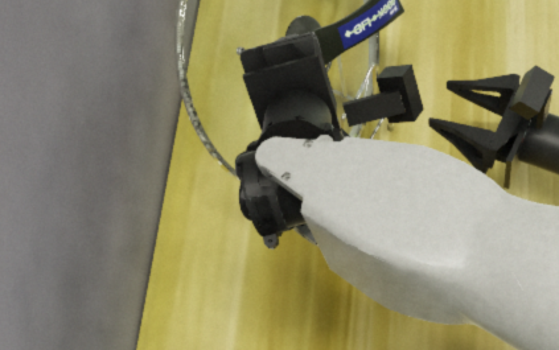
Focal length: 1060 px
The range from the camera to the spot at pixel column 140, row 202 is 43.5in.
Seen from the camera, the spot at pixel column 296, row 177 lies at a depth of 29.0in.
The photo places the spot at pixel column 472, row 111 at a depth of 49.1in.
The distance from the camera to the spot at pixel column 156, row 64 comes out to 44.8in.
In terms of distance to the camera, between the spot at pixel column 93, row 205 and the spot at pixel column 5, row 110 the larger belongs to the spot at pixel column 93, row 205.
